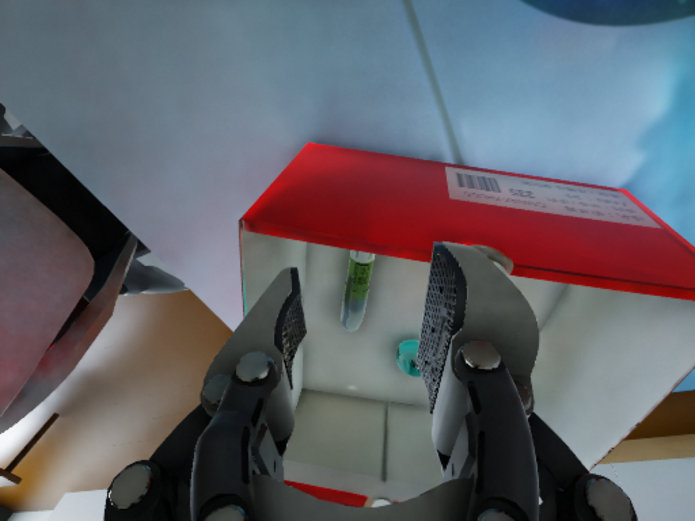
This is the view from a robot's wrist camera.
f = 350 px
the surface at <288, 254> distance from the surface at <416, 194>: 9.2 centimetres.
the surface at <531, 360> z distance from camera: 8.5 centimetres.
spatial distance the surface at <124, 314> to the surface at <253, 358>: 177.0 centimetres.
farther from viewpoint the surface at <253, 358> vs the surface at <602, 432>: The surface at <602, 432>.
